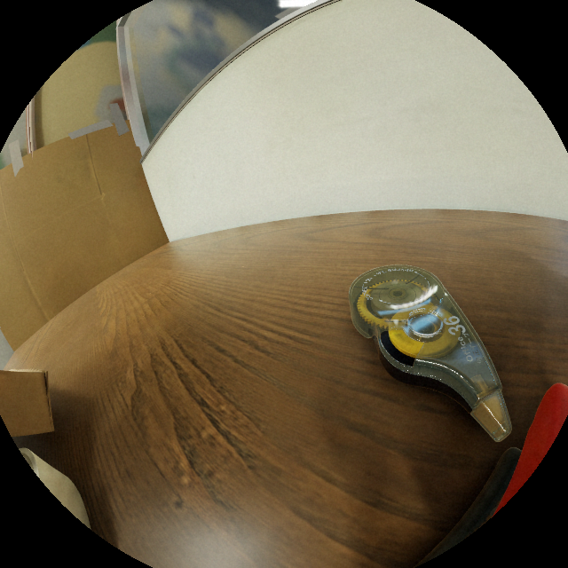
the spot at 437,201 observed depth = 23cm
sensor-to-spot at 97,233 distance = 55cm
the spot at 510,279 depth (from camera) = 8cm
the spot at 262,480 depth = 5cm
